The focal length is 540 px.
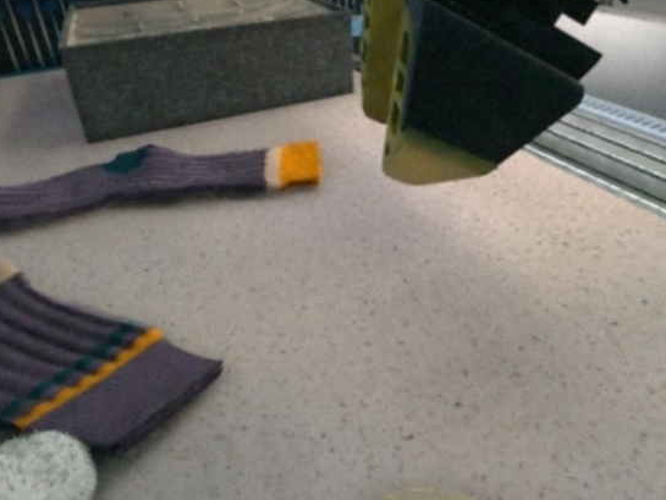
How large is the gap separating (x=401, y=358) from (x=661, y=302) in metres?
0.167

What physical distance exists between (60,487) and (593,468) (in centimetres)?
22.1

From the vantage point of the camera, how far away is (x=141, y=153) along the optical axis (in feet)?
1.708

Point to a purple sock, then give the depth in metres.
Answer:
[223,172], 0.498 metres

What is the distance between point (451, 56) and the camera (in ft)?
0.478

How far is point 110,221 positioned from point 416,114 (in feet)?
1.212

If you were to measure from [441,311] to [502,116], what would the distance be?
19.2cm

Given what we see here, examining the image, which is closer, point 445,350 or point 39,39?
point 445,350

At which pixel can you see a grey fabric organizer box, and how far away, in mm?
(159, 36), 577 mm

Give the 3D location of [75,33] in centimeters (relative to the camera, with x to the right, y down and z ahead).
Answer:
(-32.8, -28.2, 71.0)

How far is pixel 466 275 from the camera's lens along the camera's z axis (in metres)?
0.359

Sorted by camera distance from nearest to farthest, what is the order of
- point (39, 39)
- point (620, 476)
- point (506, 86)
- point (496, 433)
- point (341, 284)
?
point (506, 86) → point (620, 476) → point (496, 433) → point (341, 284) → point (39, 39)

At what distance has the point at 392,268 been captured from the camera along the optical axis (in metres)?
0.374

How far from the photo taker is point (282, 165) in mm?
489

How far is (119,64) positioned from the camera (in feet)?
1.900

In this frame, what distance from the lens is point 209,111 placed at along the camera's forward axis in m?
0.637

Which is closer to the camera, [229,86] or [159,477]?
[159,477]

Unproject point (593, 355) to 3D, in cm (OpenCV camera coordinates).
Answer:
(14.5, 5.7, 29.1)

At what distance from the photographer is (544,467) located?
0.242 meters
